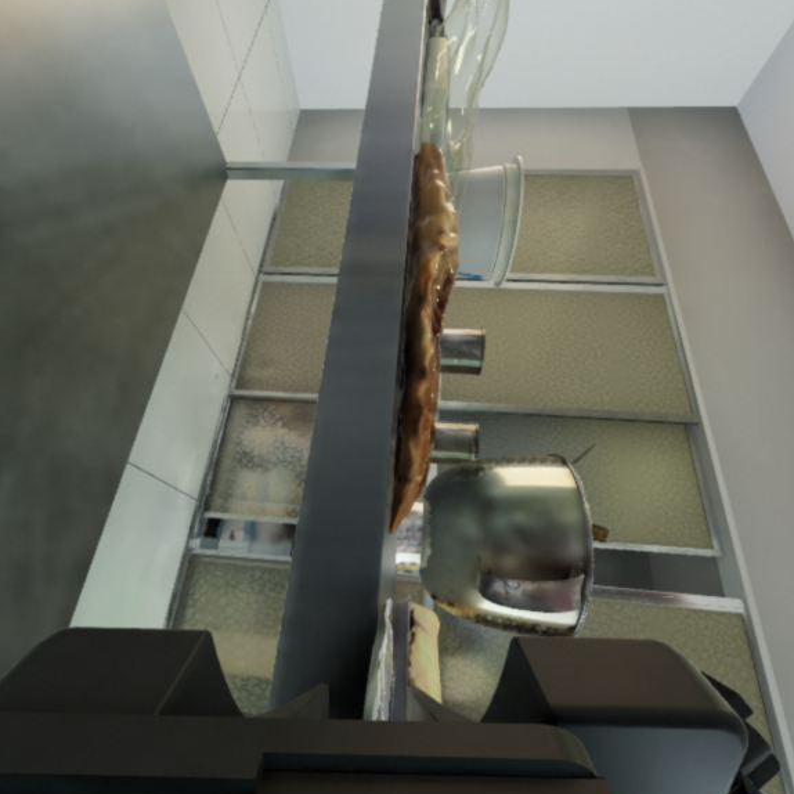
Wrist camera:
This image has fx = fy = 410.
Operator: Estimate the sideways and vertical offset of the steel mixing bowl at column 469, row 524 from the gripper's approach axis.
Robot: Right: 9.8 centimetres / down: 9.0 centimetres.
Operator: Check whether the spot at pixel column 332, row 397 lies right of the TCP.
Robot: No.
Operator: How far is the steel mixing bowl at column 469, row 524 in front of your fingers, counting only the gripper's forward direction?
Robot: 26.9 centimetres.
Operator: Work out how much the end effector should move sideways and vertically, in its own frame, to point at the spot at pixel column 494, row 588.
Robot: Right: 10.7 centimetres / down: 11.3 centimetres.
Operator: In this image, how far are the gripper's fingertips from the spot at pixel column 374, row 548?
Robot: 5.4 centimetres.
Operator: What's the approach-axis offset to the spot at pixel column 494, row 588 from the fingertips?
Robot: 19.8 centimetres.
